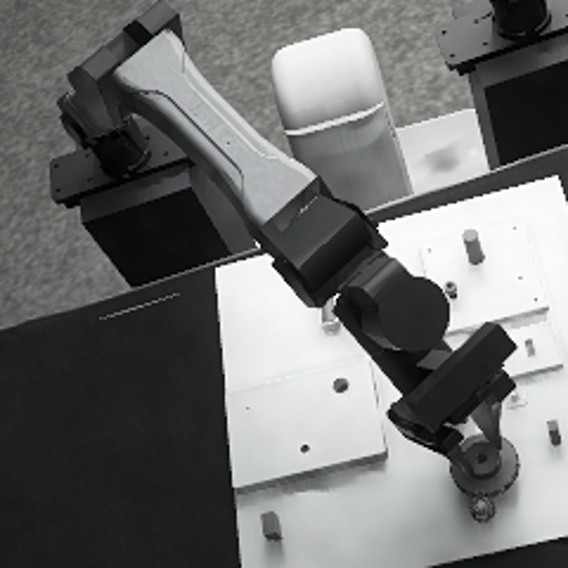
How much distance separates the camera from pixel x=450, y=536?
38.3 inches.

Need to know the nearer one: pixel x=48, y=204 or pixel x=133, y=360.
Pixel x=133, y=360.

how far pixel x=278, y=159 from pixel x=450, y=536
14.6 inches.

Guess how far pixel x=278, y=159 is from the lens.
34.6 inches.

Where along the depth axis is pixel x=214, y=439, counting from the camera?
43.6 inches.

Find the distance between pixel x=533, y=514 and the camera.
37.8 inches.

